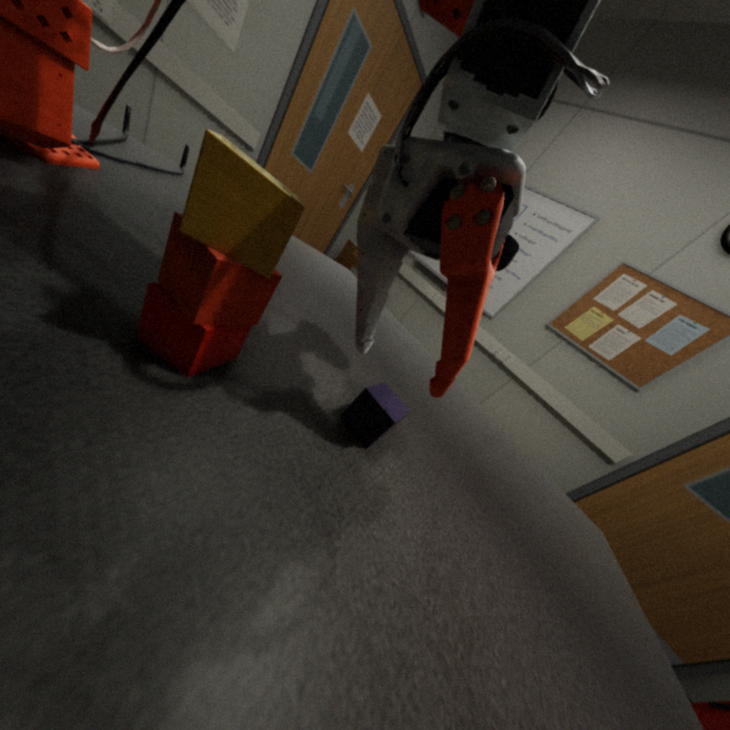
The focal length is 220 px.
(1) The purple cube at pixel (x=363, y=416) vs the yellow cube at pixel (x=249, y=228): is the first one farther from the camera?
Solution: Yes.
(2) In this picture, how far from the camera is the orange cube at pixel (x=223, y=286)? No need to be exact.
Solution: Roughly 0.08 m.
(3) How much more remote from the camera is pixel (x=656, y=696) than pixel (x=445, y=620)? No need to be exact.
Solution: Roughly 0.05 m.
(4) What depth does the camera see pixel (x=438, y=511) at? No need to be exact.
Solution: Roughly 0.14 m.
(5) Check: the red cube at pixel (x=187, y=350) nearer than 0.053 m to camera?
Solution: No.
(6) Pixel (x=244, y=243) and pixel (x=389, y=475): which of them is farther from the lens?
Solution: Pixel (x=389, y=475).
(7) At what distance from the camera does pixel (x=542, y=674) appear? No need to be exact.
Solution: Roughly 0.11 m.
